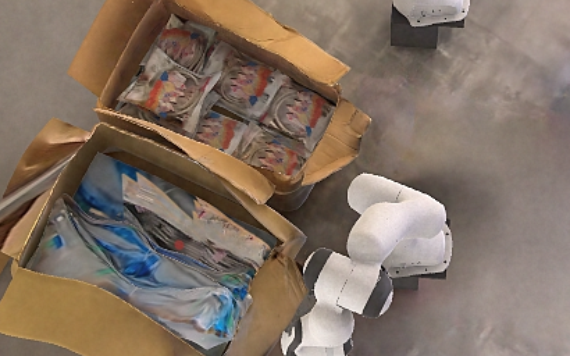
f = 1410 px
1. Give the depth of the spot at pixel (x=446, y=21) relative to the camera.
The distance between the lens and the spot at pixel (x=446, y=21) is 4.08 meters.
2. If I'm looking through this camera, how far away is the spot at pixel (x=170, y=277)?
The image puts the spot at pixel (x=170, y=277) at a depth of 3.85 meters.
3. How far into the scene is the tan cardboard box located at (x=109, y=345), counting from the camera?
The distance from the camera to the tan cardboard box located at (x=109, y=345) is 3.69 meters.
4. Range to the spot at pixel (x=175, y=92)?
The camera is separated from the spot at pixel (x=175, y=92) by 4.09 meters.
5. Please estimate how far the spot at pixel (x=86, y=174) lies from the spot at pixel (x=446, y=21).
The distance of the spot at pixel (x=86, y=174) from the spot at pixel (x=446, y=21) is about 1.14 meters.
